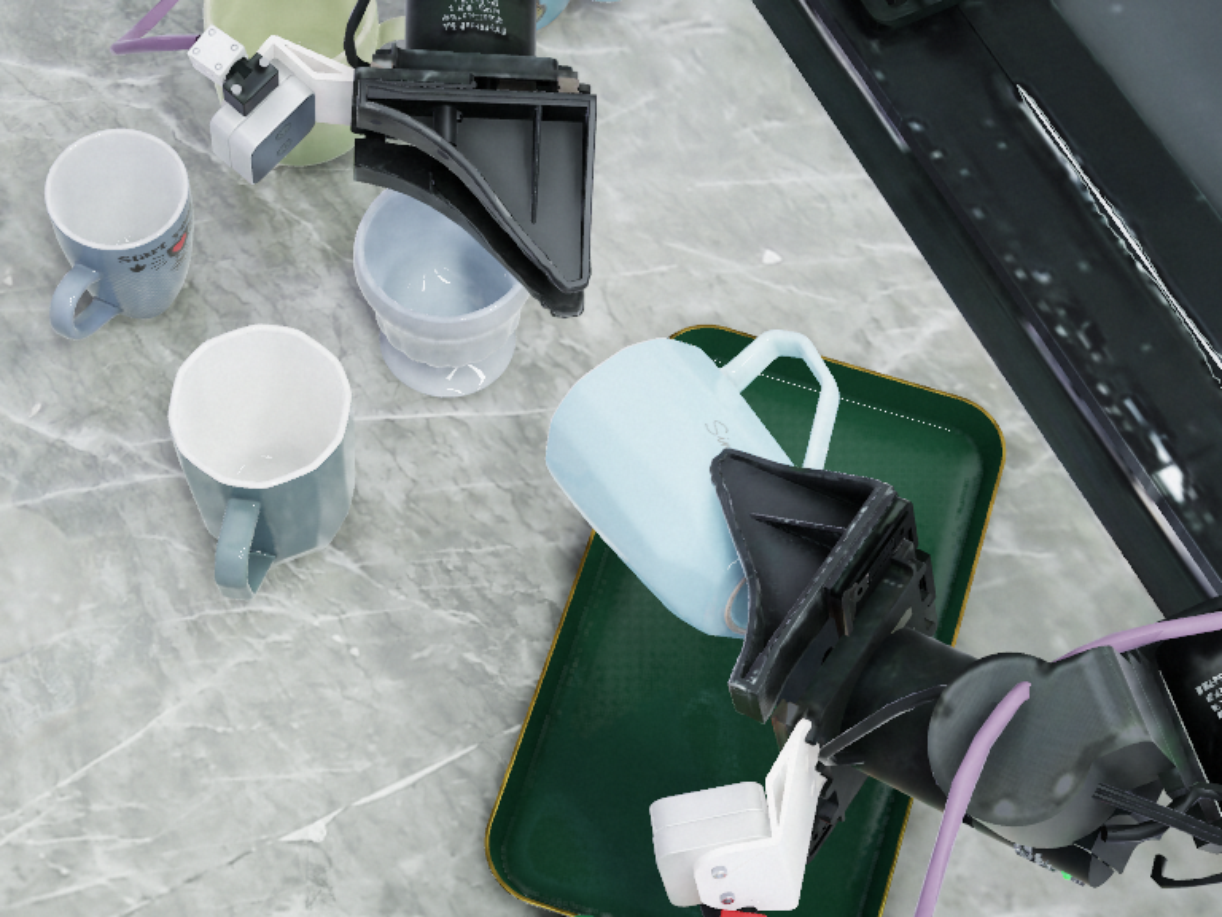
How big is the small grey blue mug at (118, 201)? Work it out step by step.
Real size ≈ 9.6 cm
Opposite edges: (116, 128), (123, 315)
Size in pixels = √((123 − 116)² + (315 − 128)²) = 187 px
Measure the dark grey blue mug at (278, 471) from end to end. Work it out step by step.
Real size ≈ 11.4 cm
Opposite edges: (236, 329), (304, 555)
Size in pixels = √((304 − 236)² + (555 − 329)²) = 236 px
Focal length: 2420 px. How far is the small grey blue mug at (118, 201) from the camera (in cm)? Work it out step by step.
Depth = focal length × real size / size in pixels = 2420 × 9.6 / 187 = 124.2 cm
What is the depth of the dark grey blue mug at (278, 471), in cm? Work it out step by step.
Depth = focal length × real size / size in pixels = 2420 × 11.4 / 236 = 116.9 cm
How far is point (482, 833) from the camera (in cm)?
112.9
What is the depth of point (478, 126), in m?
1.03
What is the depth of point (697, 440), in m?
0.96
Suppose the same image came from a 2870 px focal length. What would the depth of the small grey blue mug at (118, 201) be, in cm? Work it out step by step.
Depth = focal length × real size / size in pixels = 2870 × 9.6 / 187 = 147.3 cm
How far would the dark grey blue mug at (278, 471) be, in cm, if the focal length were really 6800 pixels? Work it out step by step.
Depth = focal length × real size / size in pixels = 6800 × 11.4 / 236 = 328.5 cm
